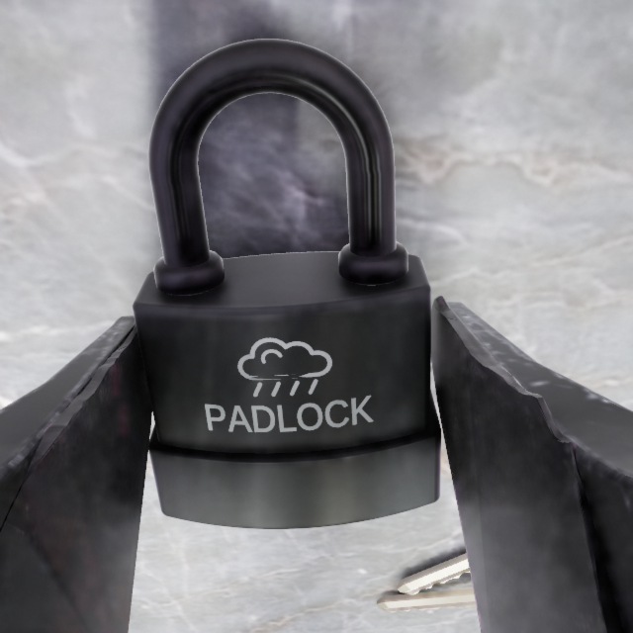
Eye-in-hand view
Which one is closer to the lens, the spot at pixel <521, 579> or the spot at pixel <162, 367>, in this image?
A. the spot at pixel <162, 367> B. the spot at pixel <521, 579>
B
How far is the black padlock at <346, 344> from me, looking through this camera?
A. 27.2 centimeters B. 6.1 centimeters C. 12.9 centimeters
C
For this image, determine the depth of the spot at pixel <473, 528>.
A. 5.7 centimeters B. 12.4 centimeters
B
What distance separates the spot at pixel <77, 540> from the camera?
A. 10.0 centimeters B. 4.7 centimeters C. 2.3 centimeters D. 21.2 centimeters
A
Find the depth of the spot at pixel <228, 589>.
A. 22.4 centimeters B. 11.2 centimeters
A
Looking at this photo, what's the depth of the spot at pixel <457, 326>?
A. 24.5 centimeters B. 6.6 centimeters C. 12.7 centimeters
C
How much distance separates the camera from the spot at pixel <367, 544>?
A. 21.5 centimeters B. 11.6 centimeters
A
